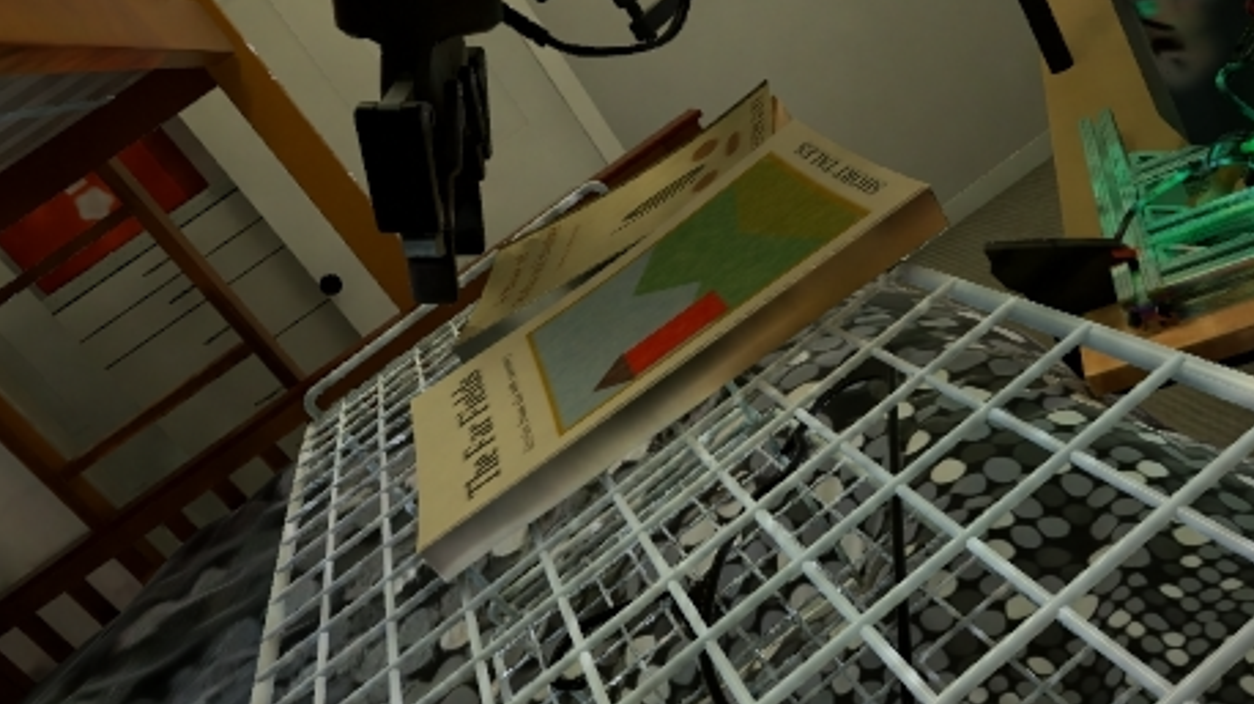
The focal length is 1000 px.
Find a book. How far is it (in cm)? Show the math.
Position in the image: (513, 434)
Edge pixels: (419, 496), (878, 167)
Size in the image = √((878 − 419)² + (496 − 167)²) = 565 px
True size ≈ 18.7 cm
Depth = focal length × true size / size in the image = 1000 × 18.7 / 565 = 33.1 cm
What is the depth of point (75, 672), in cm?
157.1
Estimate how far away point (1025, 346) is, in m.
1.056
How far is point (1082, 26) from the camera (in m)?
1.545
